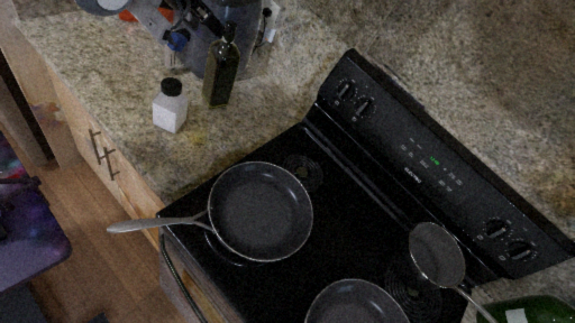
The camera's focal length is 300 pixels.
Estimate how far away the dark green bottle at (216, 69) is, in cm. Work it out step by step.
Physical size ≈ 9.6 cm
Opposite edges: (205, 68), (236, 73)
Apparent size = sqrt((236 - 205)^2 + (73 - 68)^2) = 31 px
Distance from the camera = focal length * physical size / apparent size = 300 * 9.6 / 31 = 92.9 cm
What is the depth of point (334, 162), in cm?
101.1
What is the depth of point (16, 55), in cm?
103.0
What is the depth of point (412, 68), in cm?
83.3
